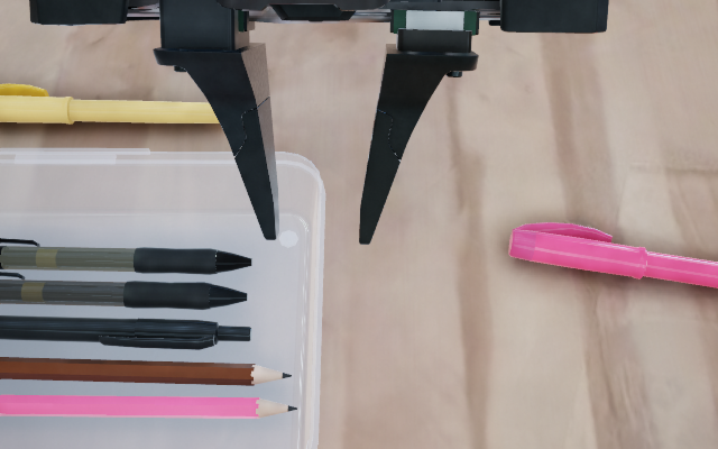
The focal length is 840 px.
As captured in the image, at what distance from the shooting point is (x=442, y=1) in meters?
0.278

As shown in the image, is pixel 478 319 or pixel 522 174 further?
pixel 522 174

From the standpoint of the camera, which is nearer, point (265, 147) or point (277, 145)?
point (265, 147)

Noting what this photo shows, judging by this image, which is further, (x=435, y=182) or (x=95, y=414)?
(x=435, y=182)

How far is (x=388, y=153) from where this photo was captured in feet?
0.933

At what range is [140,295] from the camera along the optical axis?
1.083 ft

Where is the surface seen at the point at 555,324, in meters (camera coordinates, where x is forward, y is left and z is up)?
(0.338, -0.079, -0.040)

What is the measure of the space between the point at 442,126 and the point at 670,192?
0.105 m

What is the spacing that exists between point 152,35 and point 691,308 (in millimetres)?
280

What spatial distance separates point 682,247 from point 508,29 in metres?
0.150

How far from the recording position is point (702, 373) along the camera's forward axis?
1.072ft

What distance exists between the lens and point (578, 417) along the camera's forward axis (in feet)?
1.043

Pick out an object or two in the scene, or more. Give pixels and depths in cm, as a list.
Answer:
- yellow highlighter (27,101): 38.1 cm
- black pen (189,299): 33.0 cm
- brown pencil (106,366): 31.7 cm
- pink pencil (61,408): 30.9 cm
- pink highlighter (592,244): 34.2 cm

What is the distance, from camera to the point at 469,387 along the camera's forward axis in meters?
0.324

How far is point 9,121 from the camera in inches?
15.18

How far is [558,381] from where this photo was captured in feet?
1.067

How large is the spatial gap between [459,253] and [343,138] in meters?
0.077

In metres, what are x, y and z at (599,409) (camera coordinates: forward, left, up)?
(0.319, -0.091, -0.070)
